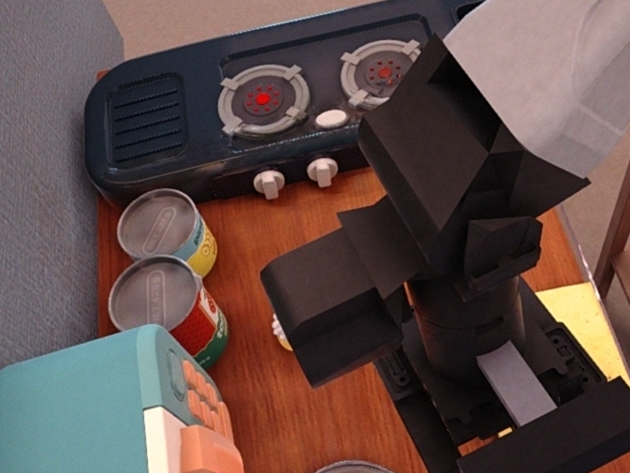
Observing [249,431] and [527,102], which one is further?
[249,431]

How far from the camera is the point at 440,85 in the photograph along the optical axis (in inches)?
11.35

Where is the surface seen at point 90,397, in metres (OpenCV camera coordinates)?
(-0.126, 0.091, 0.430)

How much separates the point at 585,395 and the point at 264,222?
1.192ft

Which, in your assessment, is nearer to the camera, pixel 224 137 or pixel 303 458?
pixel 303 458

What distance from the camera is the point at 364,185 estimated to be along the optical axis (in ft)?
2.144

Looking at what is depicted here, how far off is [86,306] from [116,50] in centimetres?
39.3

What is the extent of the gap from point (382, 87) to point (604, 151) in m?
0.391

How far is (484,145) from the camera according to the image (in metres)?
0.264

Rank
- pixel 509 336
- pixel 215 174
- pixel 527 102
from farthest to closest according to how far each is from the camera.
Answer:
1. pixel 215 174
2. pixel 509 336
3. pixel 527 102

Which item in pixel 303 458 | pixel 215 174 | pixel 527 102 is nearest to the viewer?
pixel 527 102

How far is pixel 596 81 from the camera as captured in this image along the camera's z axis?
0.799ft

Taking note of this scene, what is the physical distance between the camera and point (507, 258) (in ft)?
0.953

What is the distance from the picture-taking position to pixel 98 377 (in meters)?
0.435

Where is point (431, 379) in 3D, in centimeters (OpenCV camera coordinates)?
(6.5, 8.1, 41.3)

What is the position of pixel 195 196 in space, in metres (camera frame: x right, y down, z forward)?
(-0.105, -0.036, 0.664)

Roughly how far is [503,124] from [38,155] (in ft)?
1.513

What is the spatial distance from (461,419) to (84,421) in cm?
20.8

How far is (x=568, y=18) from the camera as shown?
244 millimetres

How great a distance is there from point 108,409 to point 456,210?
0.252 m

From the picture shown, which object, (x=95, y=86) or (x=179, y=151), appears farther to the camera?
(x=95, y=86)

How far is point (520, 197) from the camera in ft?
0.893

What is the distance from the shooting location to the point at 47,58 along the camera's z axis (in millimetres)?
682
